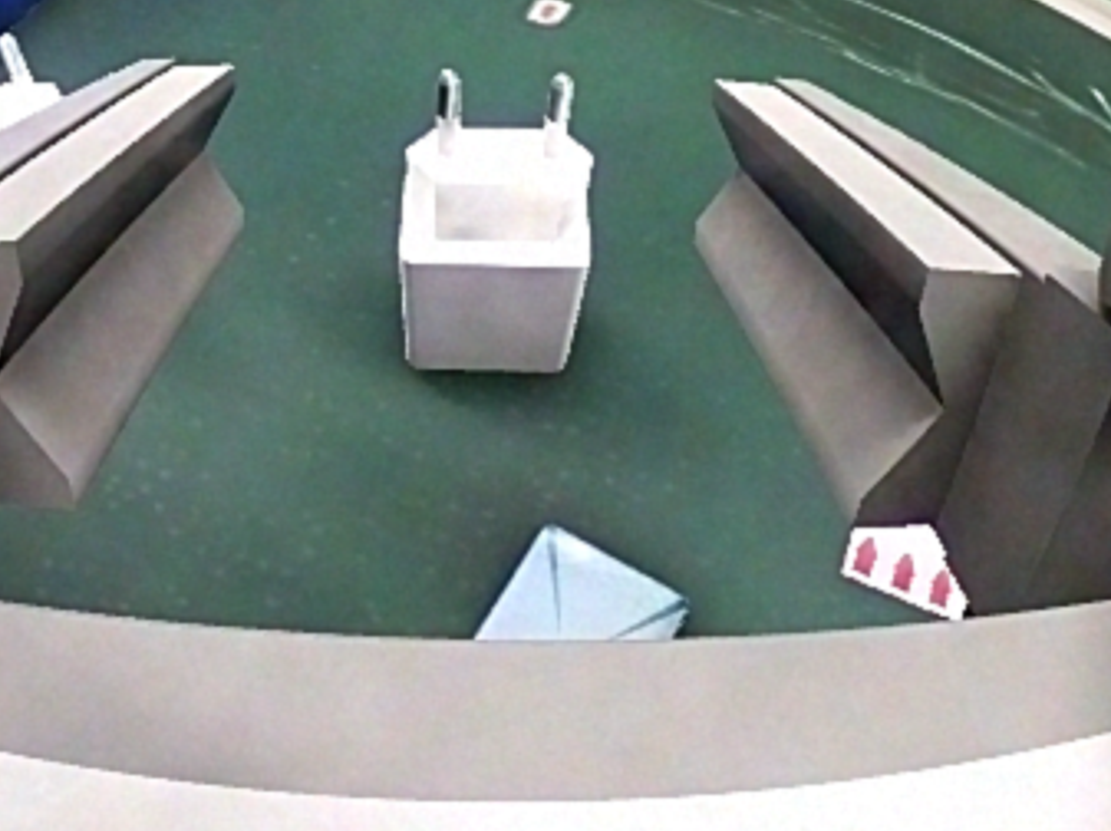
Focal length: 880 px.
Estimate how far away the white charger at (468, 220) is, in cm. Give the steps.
Actual size ≈ 3.7 cm
Edge pixels: (402, 218), (586, 224)
Size in pixels = sqrt((586 - 402)^2 + (224 - 218)^2) = 184 px
Distance from the camera = focal length * actual size / size in pixels = 880 * 3.7 / 184 = 17.7 cm
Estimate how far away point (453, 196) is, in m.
0.160
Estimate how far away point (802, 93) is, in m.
0.091
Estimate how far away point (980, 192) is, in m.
0.063
